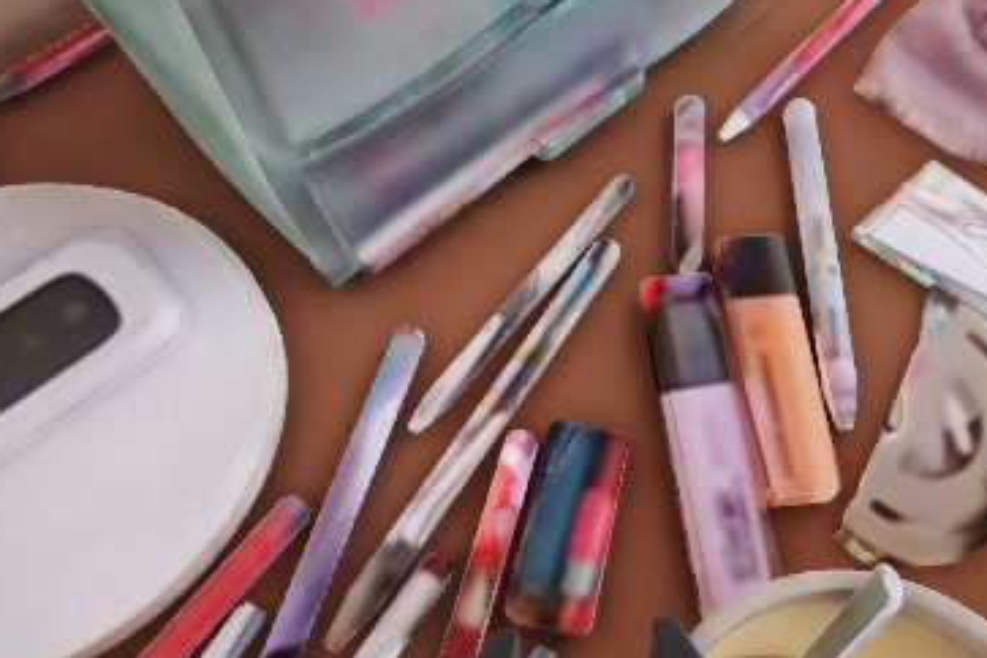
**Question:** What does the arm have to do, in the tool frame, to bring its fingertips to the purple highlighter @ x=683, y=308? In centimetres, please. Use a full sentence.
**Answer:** The fingertips will meet the purple highlighter @ x=683, y=308 after a gripper-frame move of 2.7 cm right, 1.5 cm down and 17.0 cm forward.

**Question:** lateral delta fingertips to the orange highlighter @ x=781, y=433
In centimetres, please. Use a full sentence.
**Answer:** The off-center distance of the orange highlighter @ x=781, y=433 from the gripper centerline is 5.6 cm right.

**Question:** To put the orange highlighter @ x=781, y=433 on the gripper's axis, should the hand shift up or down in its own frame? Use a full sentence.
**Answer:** For pointing at the orange highlighter @ x=781, y=433, the required vertical shift in gripper coordinates is down.

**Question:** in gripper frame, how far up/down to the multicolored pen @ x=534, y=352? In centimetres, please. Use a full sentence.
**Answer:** The up/down offset of the multicolored pen @ x=534, y=352 from the tool axis, in the gripper's own frame, is 2.6 cm down.

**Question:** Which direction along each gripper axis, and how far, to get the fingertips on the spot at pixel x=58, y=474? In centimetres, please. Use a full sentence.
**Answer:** The hand-frame displacement from the fingertips to the spot at pixel x=58, y=474 is 15.2 cm left, 4.2 cm down and 10.7 cm forward.

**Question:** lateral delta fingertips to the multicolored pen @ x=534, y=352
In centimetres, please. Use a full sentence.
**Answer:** The off-center distance of the multicolored pen @ x=534, y=352 from the gripper centerline is 2.1 cm left.

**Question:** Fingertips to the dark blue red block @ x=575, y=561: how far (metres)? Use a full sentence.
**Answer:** The straight-line distance between the gripper tips and the dark blue red block @ x=575, y=561 is 0.119 m.

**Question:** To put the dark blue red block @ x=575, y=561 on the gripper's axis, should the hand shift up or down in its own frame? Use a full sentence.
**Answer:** For pointing at the dark blue red block @ x=575, y=561, the required vertical shift in the gripper frame is down.

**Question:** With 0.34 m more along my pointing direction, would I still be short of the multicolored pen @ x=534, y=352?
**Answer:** nope

